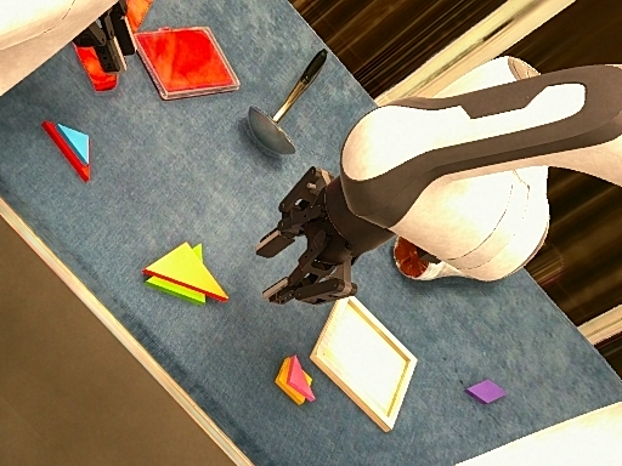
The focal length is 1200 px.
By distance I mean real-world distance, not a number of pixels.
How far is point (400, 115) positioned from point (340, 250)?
0.230 m

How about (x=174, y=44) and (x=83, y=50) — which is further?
(x=174, y=44)

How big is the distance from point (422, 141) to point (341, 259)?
9.79 inches

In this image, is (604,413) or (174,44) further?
(174,44)

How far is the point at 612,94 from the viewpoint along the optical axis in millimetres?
777

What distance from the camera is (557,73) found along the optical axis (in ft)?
2.685

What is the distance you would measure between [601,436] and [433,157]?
0.249 metres

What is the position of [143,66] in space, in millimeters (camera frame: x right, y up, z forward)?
(-177, 177, 1275)

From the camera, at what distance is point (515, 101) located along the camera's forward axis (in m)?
0.826

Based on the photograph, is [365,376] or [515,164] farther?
[365,376]

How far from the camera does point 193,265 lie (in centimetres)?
116.2

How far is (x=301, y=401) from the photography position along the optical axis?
118.4cm

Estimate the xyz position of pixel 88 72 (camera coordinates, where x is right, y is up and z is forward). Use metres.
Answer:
(-0.224, 0.161, 1.208)

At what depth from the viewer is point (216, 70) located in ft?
4.422

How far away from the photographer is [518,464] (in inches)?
27.72

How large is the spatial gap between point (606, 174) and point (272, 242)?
0.445 meters

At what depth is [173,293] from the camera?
3.733 ft
